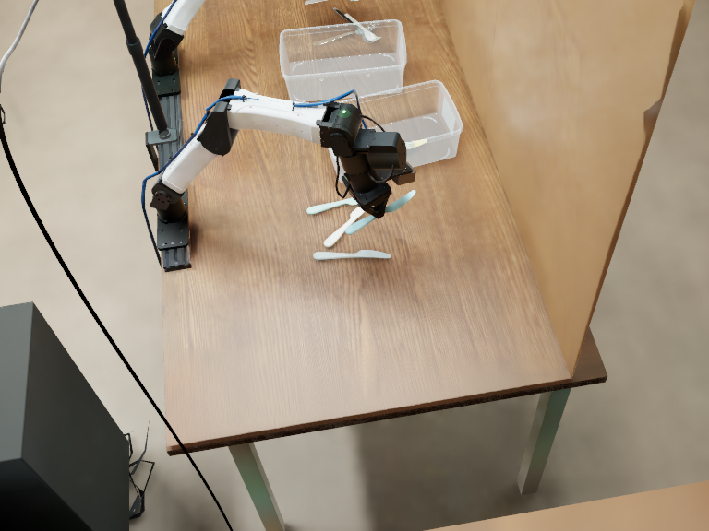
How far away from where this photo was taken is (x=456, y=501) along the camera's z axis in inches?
90.71

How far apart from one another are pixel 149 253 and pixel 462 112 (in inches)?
50.35

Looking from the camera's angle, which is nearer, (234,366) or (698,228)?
(234,366)

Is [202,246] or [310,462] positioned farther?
[310,462]

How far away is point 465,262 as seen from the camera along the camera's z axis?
6.025 feet

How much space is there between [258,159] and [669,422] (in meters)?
1.383

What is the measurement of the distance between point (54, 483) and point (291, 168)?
879mm

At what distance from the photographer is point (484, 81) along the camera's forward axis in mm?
1978

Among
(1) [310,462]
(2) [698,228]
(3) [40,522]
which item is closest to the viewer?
(3) [40,522]

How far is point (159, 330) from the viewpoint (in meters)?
2.679

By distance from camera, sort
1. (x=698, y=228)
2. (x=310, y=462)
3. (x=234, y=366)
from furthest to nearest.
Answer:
1. (x=698, y=228)
2. (x=310, y=462)
3. (x=234, y=366)

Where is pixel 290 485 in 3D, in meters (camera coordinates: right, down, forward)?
(-0.180, 0.618, 2.357)

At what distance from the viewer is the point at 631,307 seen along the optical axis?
262.7 cm

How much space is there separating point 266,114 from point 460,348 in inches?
23.98

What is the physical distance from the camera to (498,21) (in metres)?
1.766

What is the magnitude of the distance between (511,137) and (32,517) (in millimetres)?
1322

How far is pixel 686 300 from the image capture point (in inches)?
103.57

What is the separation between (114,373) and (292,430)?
114.8 centimetres

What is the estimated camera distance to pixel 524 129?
169.7 cm

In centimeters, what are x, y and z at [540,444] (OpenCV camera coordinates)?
(44.8, 43.2, 202.4)

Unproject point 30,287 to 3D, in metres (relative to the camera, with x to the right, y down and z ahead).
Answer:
(-1.081, 0.072, 2.807)

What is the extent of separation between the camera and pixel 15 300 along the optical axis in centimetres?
278.0

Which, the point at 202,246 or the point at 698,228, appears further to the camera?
the point at 698,228
